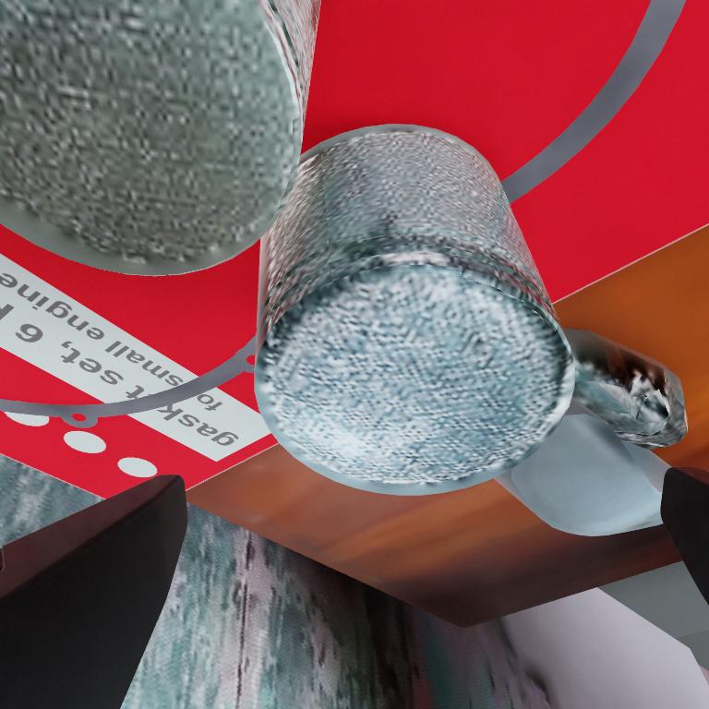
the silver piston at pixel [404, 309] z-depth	4.0 inches
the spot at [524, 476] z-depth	7.5 inches
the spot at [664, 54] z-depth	5.1 inches
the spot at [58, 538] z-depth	3.0 inches
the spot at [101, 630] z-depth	3.1 inches
